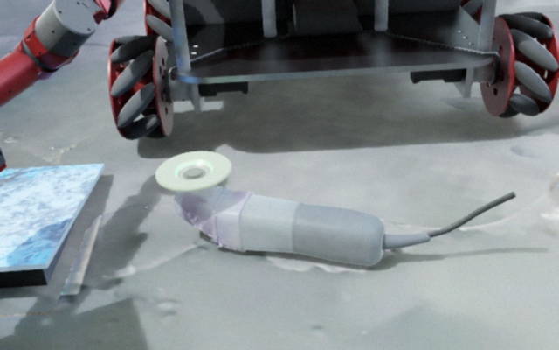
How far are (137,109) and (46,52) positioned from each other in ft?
0.778

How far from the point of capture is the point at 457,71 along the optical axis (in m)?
1.079

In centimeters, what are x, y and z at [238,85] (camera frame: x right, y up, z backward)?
(-7.0, 15.1, -108.0)

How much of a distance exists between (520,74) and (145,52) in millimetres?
596

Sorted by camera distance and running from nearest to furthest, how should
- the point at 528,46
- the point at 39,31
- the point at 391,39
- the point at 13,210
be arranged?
the point at 39,31 < the point at 13,210 < the point at 528,46 < the point at 391,39

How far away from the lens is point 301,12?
1098 mm

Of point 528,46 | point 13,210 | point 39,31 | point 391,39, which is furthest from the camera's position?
point 391,39

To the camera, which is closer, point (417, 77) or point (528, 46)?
point (528, 46)

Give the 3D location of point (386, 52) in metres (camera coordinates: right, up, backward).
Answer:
(0.172, 0.197, -1.027)

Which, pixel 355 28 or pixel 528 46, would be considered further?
pixel 355 28

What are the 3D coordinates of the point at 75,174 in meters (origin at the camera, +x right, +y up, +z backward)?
(-0.320, 0.001, -1.003)

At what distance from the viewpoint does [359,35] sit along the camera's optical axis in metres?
1.103

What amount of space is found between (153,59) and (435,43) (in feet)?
1.493

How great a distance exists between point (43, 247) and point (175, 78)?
0.337m

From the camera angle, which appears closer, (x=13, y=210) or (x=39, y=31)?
(x=39, y=31)

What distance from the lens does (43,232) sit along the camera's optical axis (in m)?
0.836

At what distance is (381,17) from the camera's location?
1106mm

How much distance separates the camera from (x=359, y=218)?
803 millimetres

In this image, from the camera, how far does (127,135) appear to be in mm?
1082

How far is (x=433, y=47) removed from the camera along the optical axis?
3.391 ft

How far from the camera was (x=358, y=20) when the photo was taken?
1.165 metres

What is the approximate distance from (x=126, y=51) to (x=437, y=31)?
524 mm

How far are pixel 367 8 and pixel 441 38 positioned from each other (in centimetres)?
18.7
